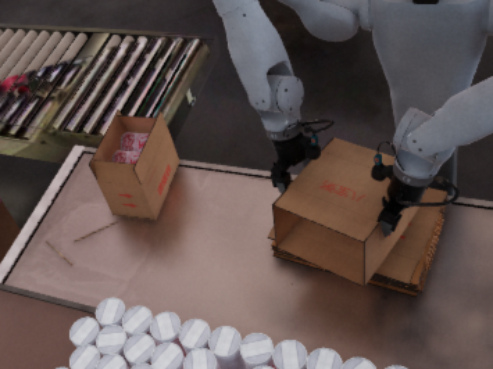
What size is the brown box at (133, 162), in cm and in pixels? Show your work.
Real size ≈ 28.7 cm
Opposite edges: (113, 214), (153, 116)
Size in the image = sqrt((153 - 113)^2 + (214 - 116)^2) = 106 px
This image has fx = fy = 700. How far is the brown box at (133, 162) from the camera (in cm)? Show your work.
Depth = focal length * real size / size in the image = 700 * 28.7 / 106 = 189.5 cm
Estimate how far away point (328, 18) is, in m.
1.481
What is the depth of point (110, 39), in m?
2.788
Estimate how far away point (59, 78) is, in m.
2.697
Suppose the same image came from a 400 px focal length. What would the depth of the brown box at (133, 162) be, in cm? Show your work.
Depth = focal length * real size / size in the image = 400 * 28.7 / 106 = 108.3 cm
